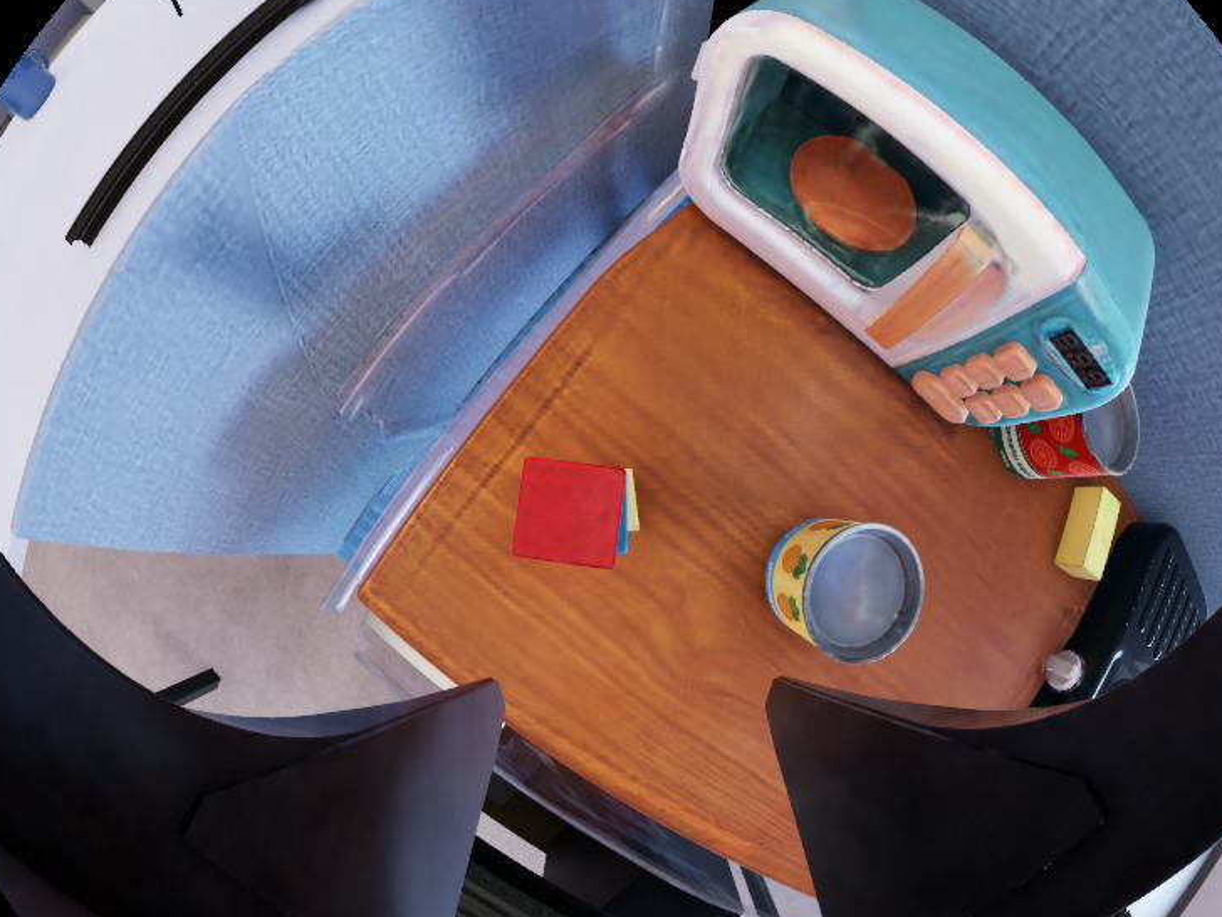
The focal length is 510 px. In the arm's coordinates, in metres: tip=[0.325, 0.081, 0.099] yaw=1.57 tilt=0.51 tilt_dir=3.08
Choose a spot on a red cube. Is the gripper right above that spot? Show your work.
Red cube: pixel (584, 523)
Where the gripper would land: (621, 584)
Error right in the picture ≈ -0.013 m
Error up in the picture ≈ 0.038 m
Picture right, in the arm's axes = (cos(yaw), sin(yaw)) = (cos(1.57), sin(1.57)) = (0.001, 1.000)
Picture up, in the arm's axes = (-sin(yaw), cos(yaw)) = (-1.000, 0.001)
Move = error right × picture right + error up × picture up = -0.013 × (0.001, 1.000) + 0.038 × (-1.000, 0.001) = (-0.038, -0.013) m
Target = tip + move = (0.325, 0.081) + (-0.038, -0.013) = (0.287, 0.068) m
Length of the move = √((-0.038)² + (-0.013)²) = 0.040 m
Lined up (within 0.02 m)? 0.040 ≥ 0.02, so no
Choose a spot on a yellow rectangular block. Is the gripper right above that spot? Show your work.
Yellow rectangular block: pixel (1080, 561)
Where the gripper would land: (621, 584)
Error right in the picture ≈ 0.308 m
Error up in the picture ≈ 0.000 m
Picture right, in the arm's axes = (cos(yaw), sin(yaw)) = (cos(1.57), sin(1.57)) = (0.001, 1.000)
Picture up, in the arm's axes = (-sin(yaw), cos(yaw)) = (-1.000, 0.001)
Move = error right × picture right + error up × picture up = 0.308 × (0.001, 1.000) + 0.000 × (-1.000, 0.001) = (0.000, 0.308) m
Target = tip + move = (0.325, 0.081) + (0.000, 0.308) = (0.325, 0.389) m
Length of the move = √(0.000² + 0.308²) = 0.308 m
Lined up (within 0.02 m)? 0.308 ≥ 0.02, so no
